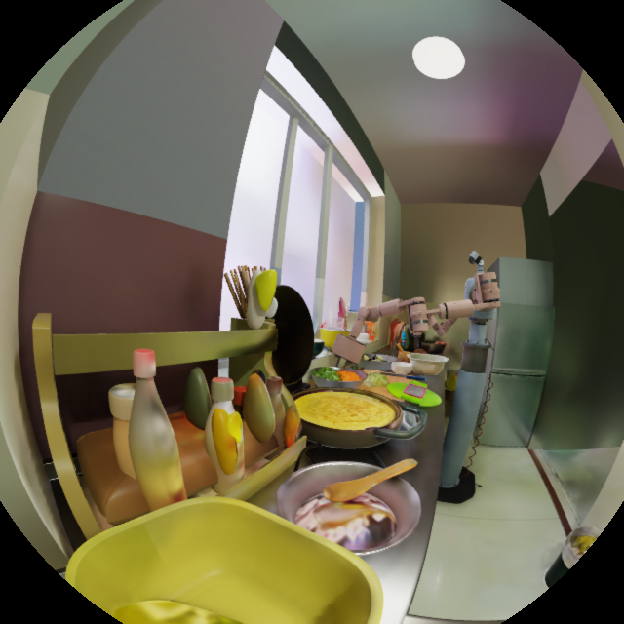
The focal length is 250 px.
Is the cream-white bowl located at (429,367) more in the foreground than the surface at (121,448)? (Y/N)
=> N.
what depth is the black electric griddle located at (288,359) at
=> 78.6 cm.
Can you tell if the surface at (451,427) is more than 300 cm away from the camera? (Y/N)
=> N.
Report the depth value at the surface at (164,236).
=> 46.4 cm.
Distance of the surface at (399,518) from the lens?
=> 29.4 cm.
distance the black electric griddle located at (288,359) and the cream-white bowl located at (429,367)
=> 94.6 cm.
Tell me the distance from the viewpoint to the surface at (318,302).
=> 134.3 cm.
